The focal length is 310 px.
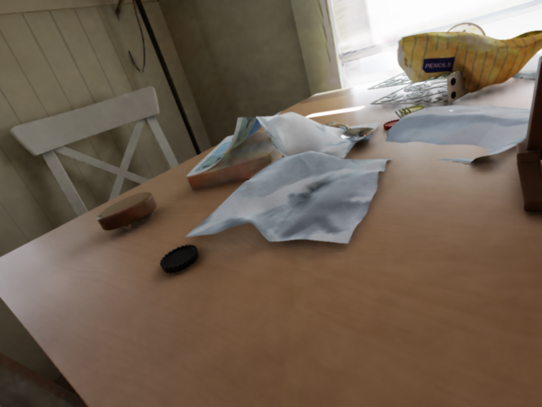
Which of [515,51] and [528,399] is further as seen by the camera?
[515,51]

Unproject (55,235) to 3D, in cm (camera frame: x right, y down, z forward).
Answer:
(-30.3, 4.4, 44.1)

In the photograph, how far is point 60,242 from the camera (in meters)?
0.405

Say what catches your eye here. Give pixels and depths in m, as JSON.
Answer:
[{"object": "dark game disc", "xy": [174, 262], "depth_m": 0.264}, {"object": "yellow pouch", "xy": [442, 53], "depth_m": 0.445}, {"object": "white crumpled sheet", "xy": [419, 129], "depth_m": 0.384}, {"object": "rounded oval block", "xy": [113, 218], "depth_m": 0.361}, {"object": "napkin", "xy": [345, 198], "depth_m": 0.280}, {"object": "chair", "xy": [46, 134], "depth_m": 0.940}]

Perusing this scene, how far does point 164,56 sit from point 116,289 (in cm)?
127.7

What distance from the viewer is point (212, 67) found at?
4.131 feet

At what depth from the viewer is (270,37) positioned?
104.3 centimetres

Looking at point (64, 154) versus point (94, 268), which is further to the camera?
point (64, 154)

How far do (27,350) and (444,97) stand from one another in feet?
4.362

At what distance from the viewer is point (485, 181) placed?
250 mm

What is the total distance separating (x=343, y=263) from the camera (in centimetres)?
20.9

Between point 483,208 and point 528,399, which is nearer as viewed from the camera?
point 528,399

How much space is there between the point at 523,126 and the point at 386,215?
18.2cm

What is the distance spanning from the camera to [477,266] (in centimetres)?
17.4

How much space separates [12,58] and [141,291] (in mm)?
1074

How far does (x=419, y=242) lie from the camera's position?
0.676 ft

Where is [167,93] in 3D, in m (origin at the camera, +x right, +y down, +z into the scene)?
(-0.435, -0.464, 1.317)

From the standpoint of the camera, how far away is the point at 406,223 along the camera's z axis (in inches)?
9.02
